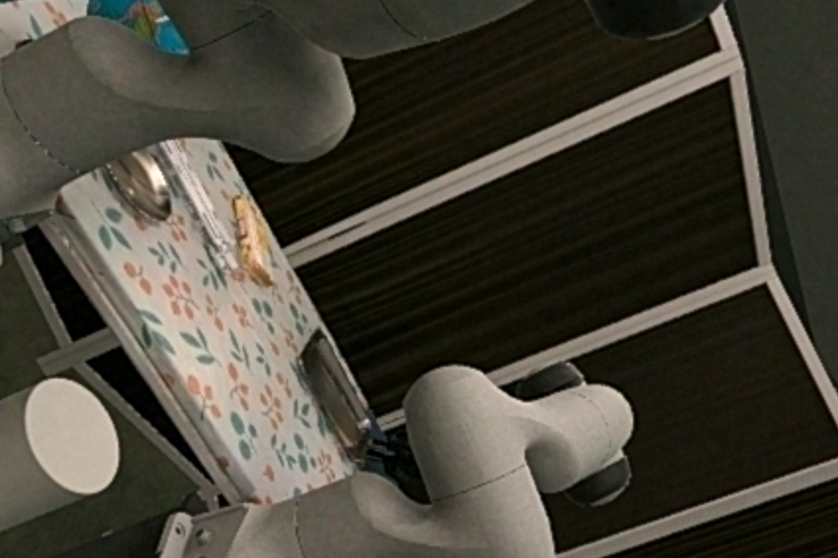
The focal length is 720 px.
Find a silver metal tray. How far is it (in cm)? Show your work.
Pixel: (351, 426)
Edges: (306, 343), (366, 454)
Size in pixels = sqrt((366 - 306)^2 + (454 - 343)^2) = 126 px
Actual size ≈ 26.4 cm
Depth = focal length * actual size / size in pixels = 720 * 26.4 / 126 = 150.9 cm
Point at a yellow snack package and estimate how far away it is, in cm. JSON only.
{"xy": [253, 243], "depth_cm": 130.3}
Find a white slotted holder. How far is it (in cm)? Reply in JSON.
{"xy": [172, 168], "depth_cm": 112.7}
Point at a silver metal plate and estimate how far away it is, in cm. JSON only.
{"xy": [154, 192], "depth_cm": 106.4}
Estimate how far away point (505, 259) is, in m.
1.722
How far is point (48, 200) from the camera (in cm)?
65.5
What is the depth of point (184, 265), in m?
1.072
